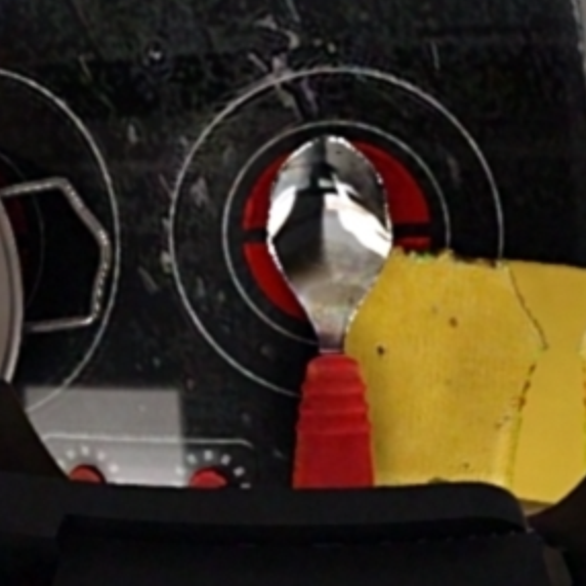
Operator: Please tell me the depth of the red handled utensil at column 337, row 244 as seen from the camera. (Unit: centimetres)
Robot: 17.2 cm
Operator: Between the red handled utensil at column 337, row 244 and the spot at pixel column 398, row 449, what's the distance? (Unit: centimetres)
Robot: 5.8 cm
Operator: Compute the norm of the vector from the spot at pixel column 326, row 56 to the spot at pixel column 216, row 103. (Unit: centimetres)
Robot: 3.3 cm
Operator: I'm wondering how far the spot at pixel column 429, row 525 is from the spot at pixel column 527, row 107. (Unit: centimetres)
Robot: 15.9 cm
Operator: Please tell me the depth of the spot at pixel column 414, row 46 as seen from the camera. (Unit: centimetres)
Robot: 17.2 cm
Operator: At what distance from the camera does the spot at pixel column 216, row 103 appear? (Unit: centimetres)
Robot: 17.6 cm
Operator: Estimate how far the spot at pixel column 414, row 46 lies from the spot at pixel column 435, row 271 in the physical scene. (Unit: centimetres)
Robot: 6.3 cm
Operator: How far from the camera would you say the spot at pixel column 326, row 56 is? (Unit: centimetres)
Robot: 17.3 cm
